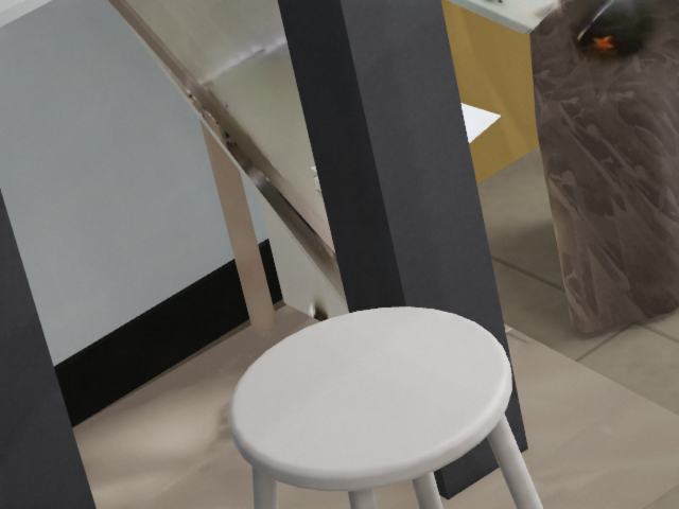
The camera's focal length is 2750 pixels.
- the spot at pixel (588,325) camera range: 3.84 m
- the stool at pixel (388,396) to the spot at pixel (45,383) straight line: 0.40 m
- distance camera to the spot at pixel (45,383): 3.13 m
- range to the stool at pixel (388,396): 3.03 m
